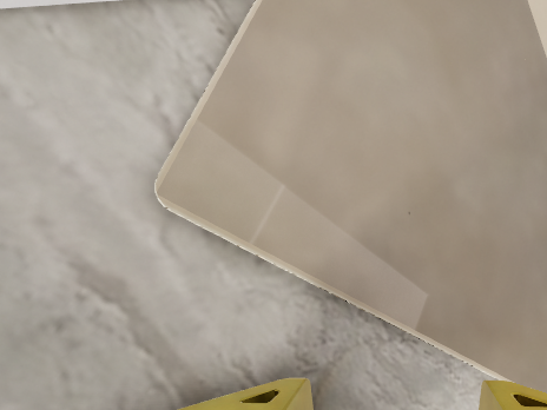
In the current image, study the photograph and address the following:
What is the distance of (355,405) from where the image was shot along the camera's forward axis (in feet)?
0.351

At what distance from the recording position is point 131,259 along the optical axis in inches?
3.68

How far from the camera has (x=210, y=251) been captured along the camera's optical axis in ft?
0.328

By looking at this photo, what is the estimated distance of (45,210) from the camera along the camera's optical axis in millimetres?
90

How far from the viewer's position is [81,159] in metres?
0.094

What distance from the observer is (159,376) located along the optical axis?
9.1 cm

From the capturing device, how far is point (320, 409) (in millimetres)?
103

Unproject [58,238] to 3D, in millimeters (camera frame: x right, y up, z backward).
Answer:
(-35, -7, -89)

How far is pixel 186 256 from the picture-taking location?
0.098m

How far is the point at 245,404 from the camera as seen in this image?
77 mm
